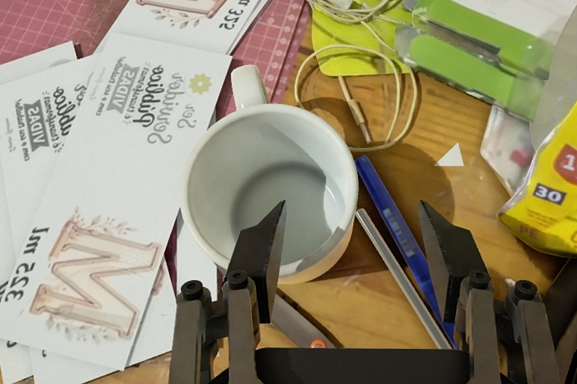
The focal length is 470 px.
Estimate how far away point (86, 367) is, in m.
0.28
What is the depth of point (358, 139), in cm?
32.5
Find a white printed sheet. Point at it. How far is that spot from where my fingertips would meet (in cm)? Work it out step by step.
Where the fingertips would meet: at (352, 204), depth ≈ 20.6 cm
White printed sheet: at (54, 302), depth ≈ 28.5 cm
Ahead = object depth - fingertip depth = 28.5 - 20.6 = 7.9 cm
Right of the fingertips ≈ -18.0 cm
Down from the fingertips ≈ 6.7 cm
Total distance = sqrt(ahead^2 + right^2 + down^2) = sqrt(7.9^2 + (-18.0)^2 + 6.7^2) = 20.8 cm
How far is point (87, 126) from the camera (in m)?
0.32
